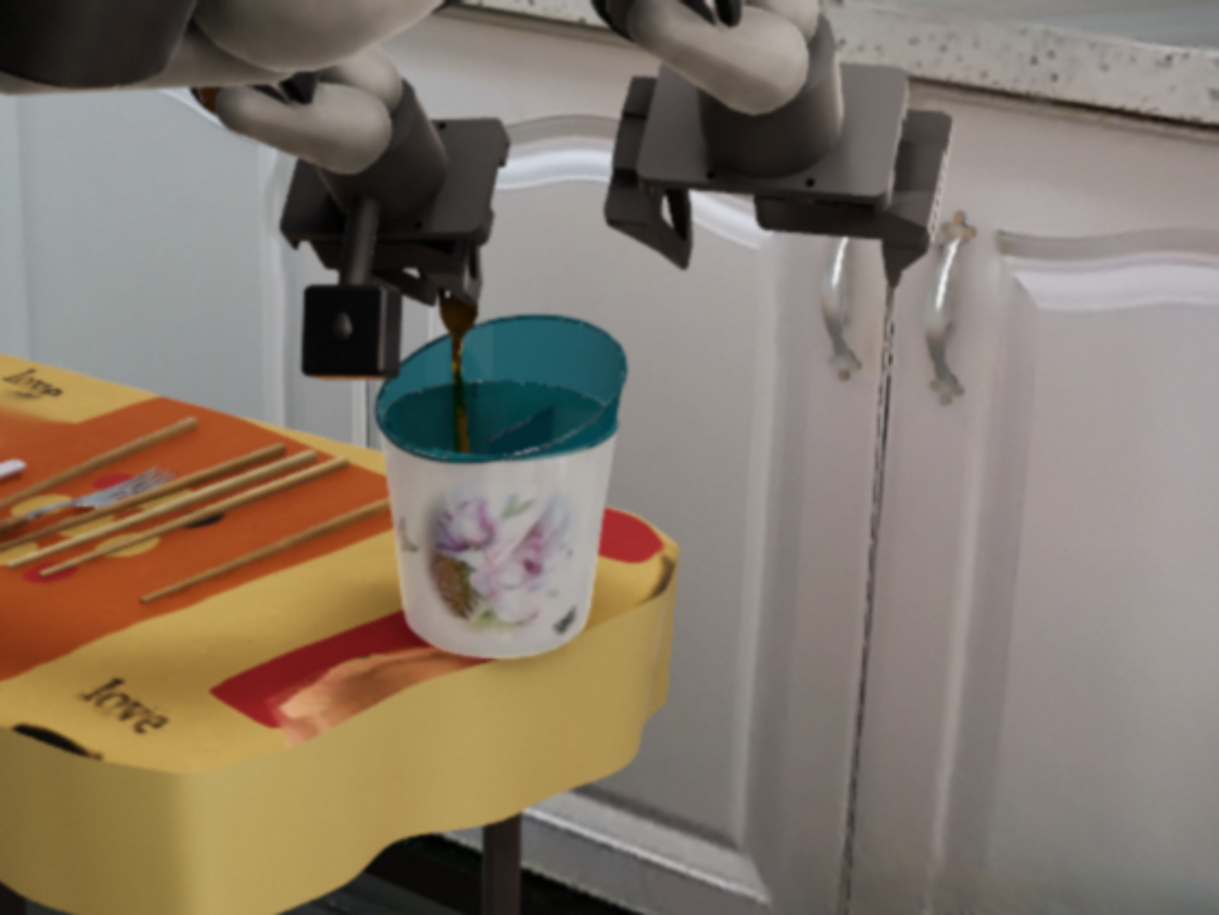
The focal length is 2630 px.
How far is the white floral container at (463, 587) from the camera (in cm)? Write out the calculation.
Real size: about 18.1 cm
Edge pixels: (459, 653), (512, 315)
Size in pixels = sqrt((512 - 459)^2 + (653 - 315)^2) = 342 px
Depth = focal length * real size / size in pixels = 2630 * 18.1 / 342 = 139.2 cm
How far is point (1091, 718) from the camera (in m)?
1.619
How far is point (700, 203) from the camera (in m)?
1.702
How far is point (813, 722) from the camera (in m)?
1.761
